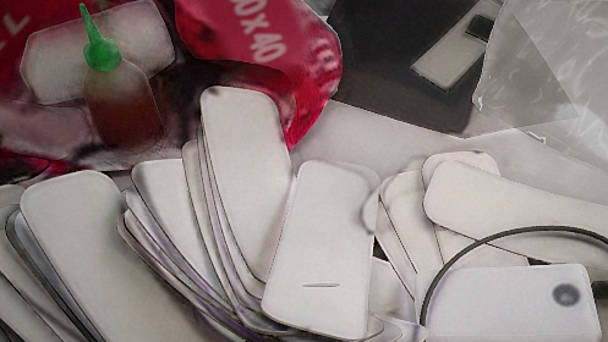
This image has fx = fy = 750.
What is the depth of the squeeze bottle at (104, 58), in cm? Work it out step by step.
Real size ≈ 14.1 cm
Edges: (83, 3), (140, 153)
Size in the image = √((140 - 83)² + (153 - 3)²) = 160 px
Distance from the camera = focal length × real size / size in the image = 750 × 14.1 / 160 = 66.1 cm
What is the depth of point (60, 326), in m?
0.521
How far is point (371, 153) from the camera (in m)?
0.719
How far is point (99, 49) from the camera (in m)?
0.622
